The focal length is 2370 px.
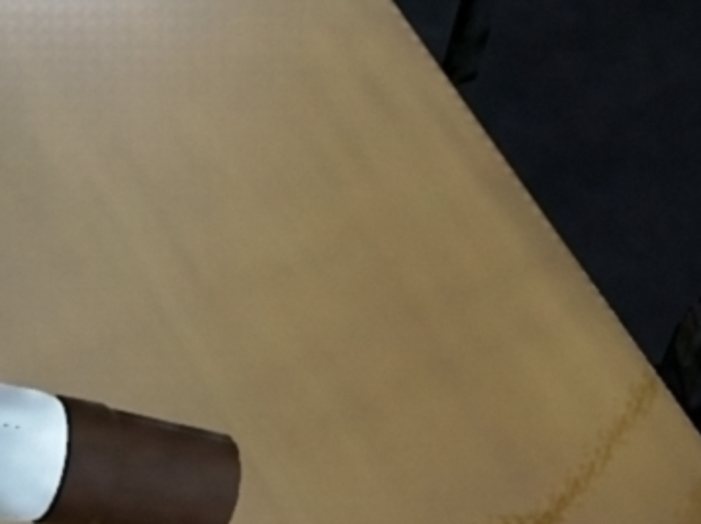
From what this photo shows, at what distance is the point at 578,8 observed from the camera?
1.657m

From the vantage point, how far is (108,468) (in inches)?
12.90

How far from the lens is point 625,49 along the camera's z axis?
5.389 ft

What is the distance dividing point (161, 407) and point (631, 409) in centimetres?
10.8

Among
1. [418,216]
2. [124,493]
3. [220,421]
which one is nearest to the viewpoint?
[124,493]

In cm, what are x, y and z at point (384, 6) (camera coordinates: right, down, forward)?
(0.9, -6.5, 60.4)

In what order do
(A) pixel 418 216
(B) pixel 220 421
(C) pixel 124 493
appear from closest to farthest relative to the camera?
1. (C) pixel 124 493
2. (B) pixel 220 421
3. (A) pixel 418 216

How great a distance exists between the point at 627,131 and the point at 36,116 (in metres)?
1.067

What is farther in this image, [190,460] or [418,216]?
[418,216]

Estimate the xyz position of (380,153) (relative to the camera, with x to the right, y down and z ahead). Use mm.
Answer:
(7, -27, 579)

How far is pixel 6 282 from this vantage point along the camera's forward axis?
1.791ft

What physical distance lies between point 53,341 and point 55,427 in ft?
0.707

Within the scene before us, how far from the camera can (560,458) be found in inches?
21.22

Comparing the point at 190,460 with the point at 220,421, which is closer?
the point at 190,460

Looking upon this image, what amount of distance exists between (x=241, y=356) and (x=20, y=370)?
50mm

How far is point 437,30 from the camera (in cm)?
163.2

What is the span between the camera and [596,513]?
533 millimetres

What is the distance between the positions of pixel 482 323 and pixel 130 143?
9.6cm

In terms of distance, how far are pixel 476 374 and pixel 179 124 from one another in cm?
9.7

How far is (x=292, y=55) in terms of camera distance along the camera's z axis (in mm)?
591

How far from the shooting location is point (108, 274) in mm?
551

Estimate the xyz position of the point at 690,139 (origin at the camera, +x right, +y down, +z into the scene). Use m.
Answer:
(0.230, -0.083, 1.607)
